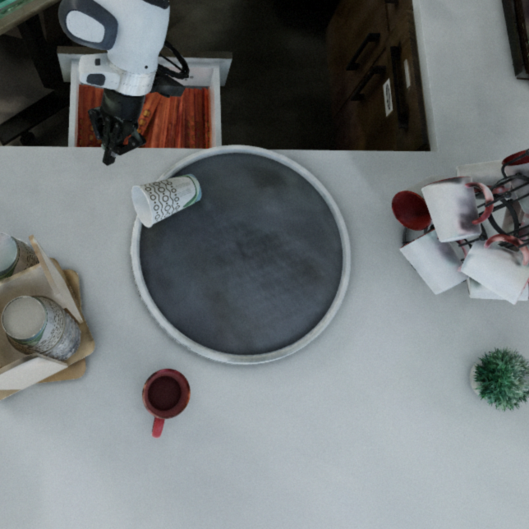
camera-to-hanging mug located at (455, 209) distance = 118 centimetres
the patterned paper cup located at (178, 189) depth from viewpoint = 134 centimetres
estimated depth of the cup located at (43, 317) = 91 centimetres
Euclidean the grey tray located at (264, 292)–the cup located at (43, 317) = 57 centimetres
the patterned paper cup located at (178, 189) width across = 7 centimetres
